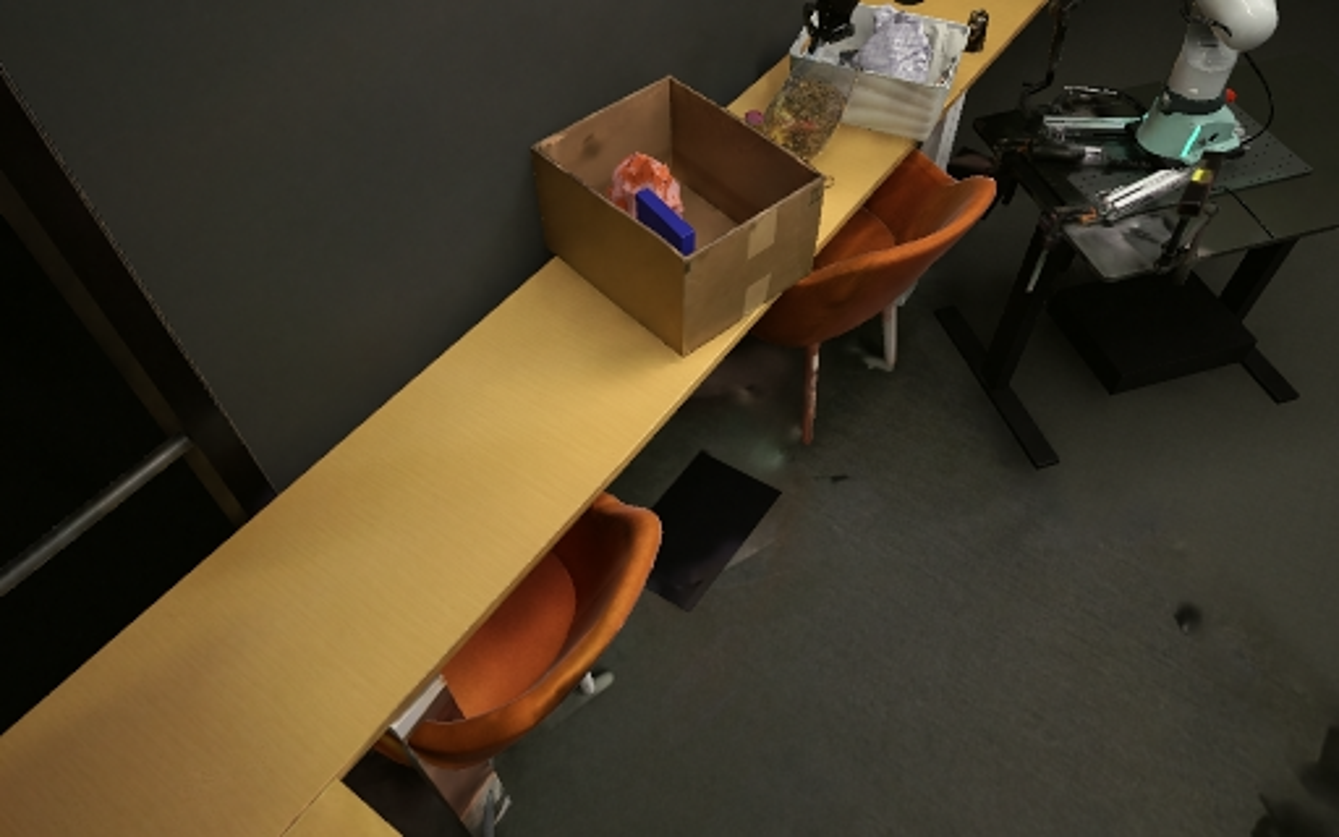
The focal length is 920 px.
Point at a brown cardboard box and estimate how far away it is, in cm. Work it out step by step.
Position in the image: (736, 255)
Opposite edges: (573, 122), (782, 290)
Size in the image = √((782 − 573)² + (290 − 122)²) = 268 px
Real size ≈ 54.9 cm
Distance from the camera = focal length × real size / size in the image = 920 × 54.9 / 268 = 188.5 cm
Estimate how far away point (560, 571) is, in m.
1.901
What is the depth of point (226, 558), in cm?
158.0
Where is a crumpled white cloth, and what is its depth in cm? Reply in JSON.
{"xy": [950, 45], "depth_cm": 220.3}
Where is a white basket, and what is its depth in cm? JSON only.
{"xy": [898, 98], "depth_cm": 218.9}
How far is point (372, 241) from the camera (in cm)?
161.3
